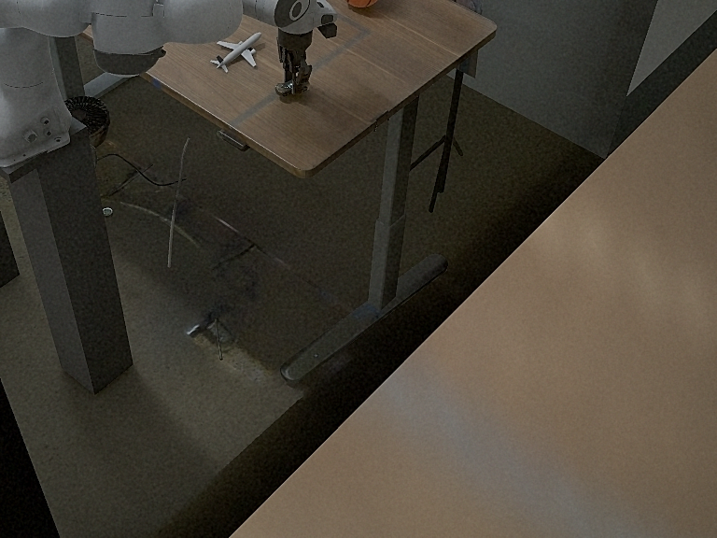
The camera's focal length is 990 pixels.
(1) Which is nearer in depth, the spot at pixel (583, 17) or the toy airplane at (243, 47)?
Solution: It looks like the toy airplane at (243, 47) is nearer.
(2) the spot at pixel (204, 286) vs the spot at pixel (158, 479), which is further away
Solution: The more distant is the spot at pixel (204, 286).
(3) Estimate the camera's range to the spot at pixel (281, 276). Use m.
Solution: Estimated at 3.03m.
(4) depth of the spot at pixel (72, 411)
Use m.
Solution: Close to 2.68m.
